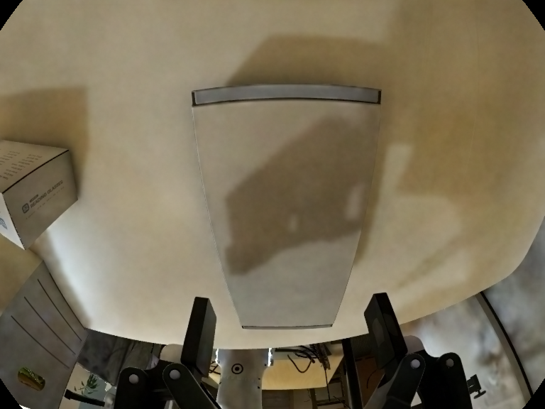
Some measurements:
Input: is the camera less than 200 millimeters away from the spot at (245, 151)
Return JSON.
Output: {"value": true}
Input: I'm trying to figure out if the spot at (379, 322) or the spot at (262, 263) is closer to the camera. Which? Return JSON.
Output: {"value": "spot at (379, 322)"}
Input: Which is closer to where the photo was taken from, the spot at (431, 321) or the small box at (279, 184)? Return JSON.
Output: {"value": "small box at (279, 184)"}
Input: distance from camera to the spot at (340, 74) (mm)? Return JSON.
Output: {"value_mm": 114}
